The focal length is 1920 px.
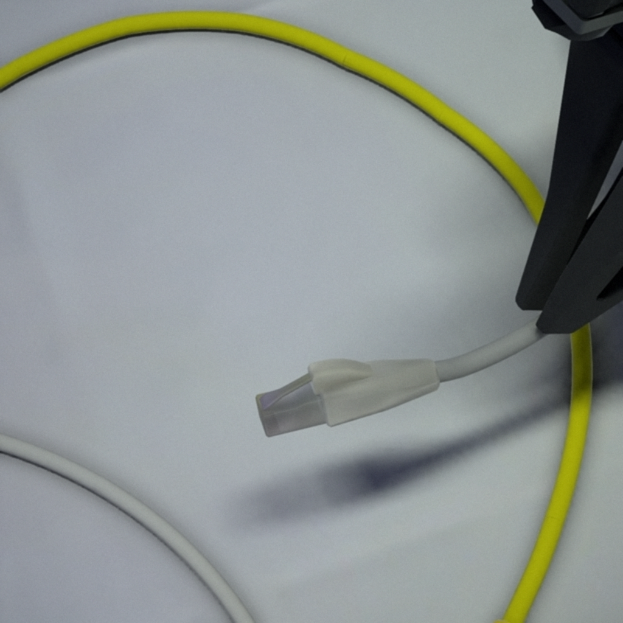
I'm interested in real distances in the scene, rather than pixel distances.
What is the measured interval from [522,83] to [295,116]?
0.237 ft

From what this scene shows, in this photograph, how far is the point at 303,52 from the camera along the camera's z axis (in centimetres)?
61.5

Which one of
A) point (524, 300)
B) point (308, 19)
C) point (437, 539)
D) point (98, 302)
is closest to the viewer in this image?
point (524, 300)

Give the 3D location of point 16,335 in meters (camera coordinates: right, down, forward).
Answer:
(-0.087, 0.007, 0.565)

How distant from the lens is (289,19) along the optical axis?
0.623 metres

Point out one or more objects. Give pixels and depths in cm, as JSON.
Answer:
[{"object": "gray network cable", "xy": [493, 349], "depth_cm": 47.5}, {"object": "light gray cable plug", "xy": [384, 388], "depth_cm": 46.2}, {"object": "yellow network cable", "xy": [310, 42], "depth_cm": 61.0}, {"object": "white network cable", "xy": [99, 482], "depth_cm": 53.3}]

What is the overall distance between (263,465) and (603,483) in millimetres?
95

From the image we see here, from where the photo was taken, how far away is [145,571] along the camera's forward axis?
1.718 feet

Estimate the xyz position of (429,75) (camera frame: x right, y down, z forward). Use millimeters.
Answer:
(37, -75, 608)

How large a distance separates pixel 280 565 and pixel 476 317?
0.096 m

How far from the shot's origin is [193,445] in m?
0.543

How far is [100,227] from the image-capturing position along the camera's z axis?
58.4 centimetres

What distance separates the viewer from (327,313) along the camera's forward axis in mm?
564

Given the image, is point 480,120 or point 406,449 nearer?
point 406,449

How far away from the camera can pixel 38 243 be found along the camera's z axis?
0.582m

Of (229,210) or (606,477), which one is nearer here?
(606,477)

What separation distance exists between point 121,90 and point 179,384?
11.0cm

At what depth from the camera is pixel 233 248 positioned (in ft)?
1.894
